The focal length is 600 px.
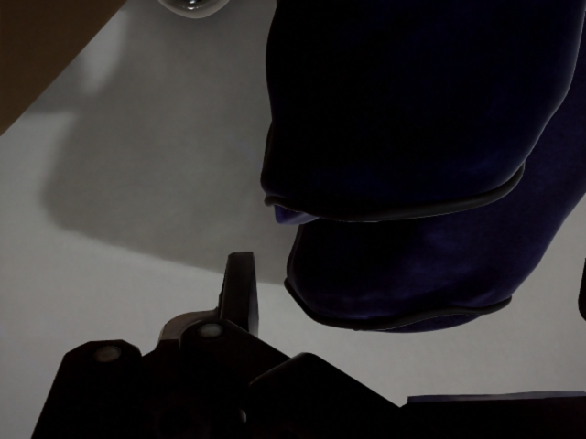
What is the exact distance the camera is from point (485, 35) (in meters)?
0.139

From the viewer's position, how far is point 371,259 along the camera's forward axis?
227mm

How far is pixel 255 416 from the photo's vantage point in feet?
0.313

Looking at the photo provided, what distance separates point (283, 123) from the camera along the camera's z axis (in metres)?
0.163

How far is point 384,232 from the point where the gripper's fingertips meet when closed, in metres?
0.055

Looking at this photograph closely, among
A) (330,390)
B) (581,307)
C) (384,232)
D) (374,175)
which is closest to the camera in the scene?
(330,390)

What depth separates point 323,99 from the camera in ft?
0.479

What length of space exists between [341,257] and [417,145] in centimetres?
10.5

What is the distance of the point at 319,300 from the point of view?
0.777 feet

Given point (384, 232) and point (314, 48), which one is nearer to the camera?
point (314, 48)

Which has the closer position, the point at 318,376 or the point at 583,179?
the point at 318,376

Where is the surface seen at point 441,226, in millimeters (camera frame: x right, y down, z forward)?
(54, 2, 218)

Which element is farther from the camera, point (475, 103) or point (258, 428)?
point (475, 103)

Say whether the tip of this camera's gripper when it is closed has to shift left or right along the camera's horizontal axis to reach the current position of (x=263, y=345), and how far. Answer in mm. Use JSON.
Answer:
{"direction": "left", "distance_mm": 38}

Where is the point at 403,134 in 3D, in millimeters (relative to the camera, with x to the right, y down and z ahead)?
(25, -19, 136)

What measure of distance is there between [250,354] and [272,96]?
0.276 feet

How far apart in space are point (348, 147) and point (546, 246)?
0.467 feet

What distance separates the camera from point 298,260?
0.252 meters

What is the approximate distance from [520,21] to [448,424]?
0.095 m

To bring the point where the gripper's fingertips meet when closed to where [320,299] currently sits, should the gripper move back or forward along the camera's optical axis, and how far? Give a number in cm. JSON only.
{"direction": "forward", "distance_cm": 6.4}

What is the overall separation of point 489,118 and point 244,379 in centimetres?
8.0

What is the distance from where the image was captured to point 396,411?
0.275ft

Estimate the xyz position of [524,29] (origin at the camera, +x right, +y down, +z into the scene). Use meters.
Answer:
(0.054, -0.044, 0.139)

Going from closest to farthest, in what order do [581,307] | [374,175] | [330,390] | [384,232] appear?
[330,390] → [374,175] → [581,307] → [384,232]

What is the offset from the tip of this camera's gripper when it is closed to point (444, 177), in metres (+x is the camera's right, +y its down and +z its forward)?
(0.000, -0.021, -0.040)

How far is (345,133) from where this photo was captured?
141 millimetres

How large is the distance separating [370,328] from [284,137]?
0.097m
